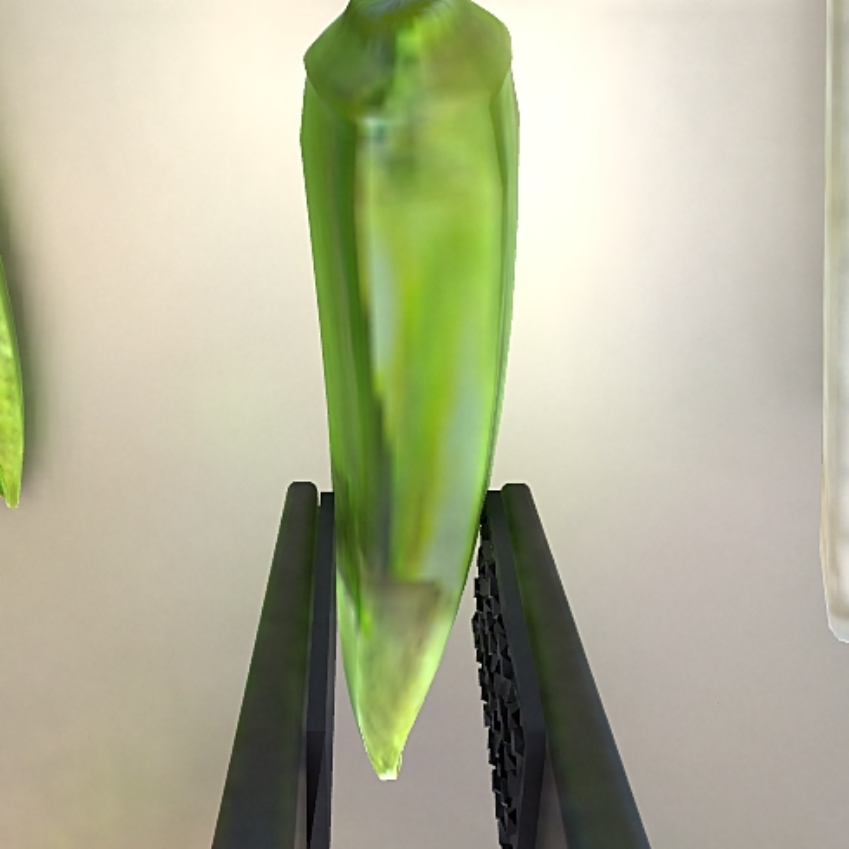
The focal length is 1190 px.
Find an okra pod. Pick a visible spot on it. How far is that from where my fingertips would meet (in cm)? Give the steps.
Where the fingertips would meet: at (407, 560), depth ≈ 17.1 cm
Okra pod: at (401, 255), depth ≈ 12.5 cm
Ahead = object depth - fingertip depth = 12.5 - 17.1 = -4.6 cm
Right of the fingertips ≈ -0.2 cm
Down from the fingertips ≈ -3.4 cm
Total distance = √(ahead² + right² + down²) = √((-4.6)² + (-0.2)² + (-3.4)²) = 5.7 cm
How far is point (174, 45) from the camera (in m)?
0.31
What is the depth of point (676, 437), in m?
0.38
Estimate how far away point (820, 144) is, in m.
0.30
